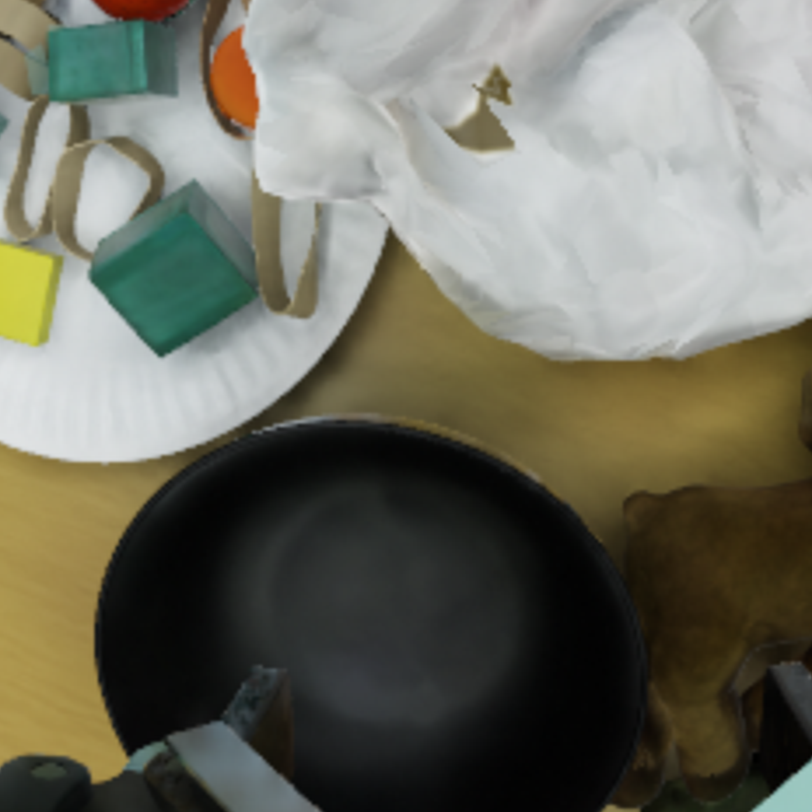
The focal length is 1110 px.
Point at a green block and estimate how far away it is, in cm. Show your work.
Position in the image: (162, 260)
Endpoints: (140, 217), (213, 327)
Apparent size = √((213 − 140)² + (327 − 217)²) = 132 px
Physical size ≈ 4.2 cm
Depth = focal length × physical size ÷ apparent size = 1110 × 4.2 ÷ 132 = 35.3 cm
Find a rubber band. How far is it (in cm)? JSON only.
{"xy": [61, 222], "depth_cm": 36.2}
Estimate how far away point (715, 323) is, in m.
0.321
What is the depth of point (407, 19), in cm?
28.4
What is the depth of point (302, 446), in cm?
35.4
